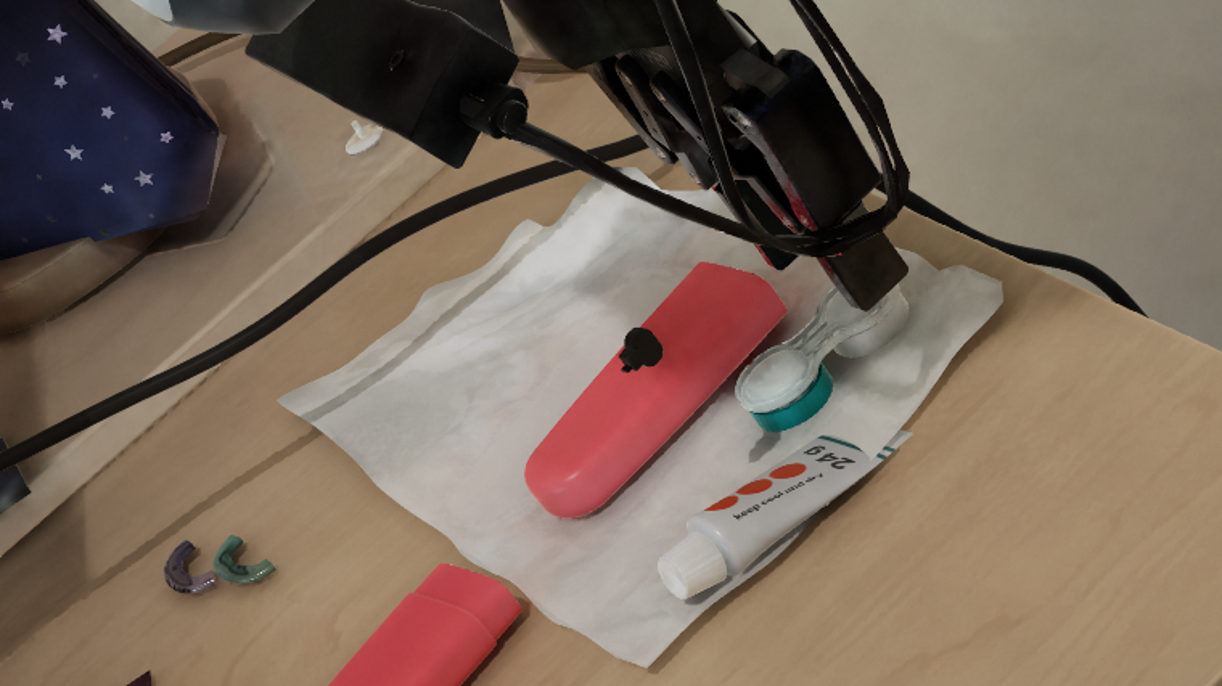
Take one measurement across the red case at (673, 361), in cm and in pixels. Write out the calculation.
True size ≈ 10.8 cm
Opposite edges: (541, 505), (755, 274)
Apparent size = √((755 − 541)² + (505 − 274)²) = 315 px
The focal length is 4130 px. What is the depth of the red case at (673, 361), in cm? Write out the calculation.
Depth = focal length × true size / apparent size = 4130 × 10.8 / 315 = 141.6 cm
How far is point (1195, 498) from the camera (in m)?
1.230
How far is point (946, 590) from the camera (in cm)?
125.9
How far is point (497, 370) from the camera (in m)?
1.491
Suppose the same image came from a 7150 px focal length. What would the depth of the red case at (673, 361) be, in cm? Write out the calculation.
Depth = focal length × true size / apparent size = 7150 × 10.8 / 315 = 245.1 cm
